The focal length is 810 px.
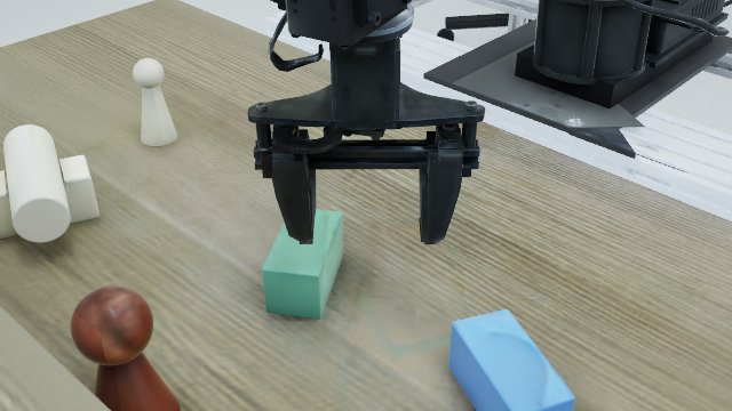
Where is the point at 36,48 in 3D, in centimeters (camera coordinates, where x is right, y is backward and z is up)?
(-28.8, -70.7, 13.7)

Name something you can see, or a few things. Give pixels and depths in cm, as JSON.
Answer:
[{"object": "red pawn", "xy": [106, 330], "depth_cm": 31.3}, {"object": "green block", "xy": [284, 281], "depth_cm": 40.4}, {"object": "blue block", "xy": [503, 367], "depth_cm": 34.6}, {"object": "plain cylinder", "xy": [32, 195], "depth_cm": 43.2}, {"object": "plain pawn", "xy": [156, 133], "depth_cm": 55.8}]

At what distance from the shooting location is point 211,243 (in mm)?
470

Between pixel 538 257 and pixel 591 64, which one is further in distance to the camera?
pixel 591 64

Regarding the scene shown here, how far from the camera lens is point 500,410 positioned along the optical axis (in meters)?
0.337

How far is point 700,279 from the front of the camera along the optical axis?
1.448 feet

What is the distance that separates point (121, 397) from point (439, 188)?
0.527ft

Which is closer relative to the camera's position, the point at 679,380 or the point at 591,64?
the point at 679,380

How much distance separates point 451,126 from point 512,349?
4.00 inches

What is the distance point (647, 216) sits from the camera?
49.1 centimetres

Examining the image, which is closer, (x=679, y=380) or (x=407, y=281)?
(x=679, y=380)

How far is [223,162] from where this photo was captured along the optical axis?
1.790 feet

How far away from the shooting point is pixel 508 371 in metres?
0.344

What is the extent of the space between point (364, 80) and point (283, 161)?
0.050 m

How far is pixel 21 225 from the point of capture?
43.5 centimetres

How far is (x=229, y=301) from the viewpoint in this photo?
42.7cm

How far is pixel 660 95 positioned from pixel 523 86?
4.15 inches

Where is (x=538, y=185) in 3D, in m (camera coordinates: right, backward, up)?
(0.111, -0.520, 0.013)
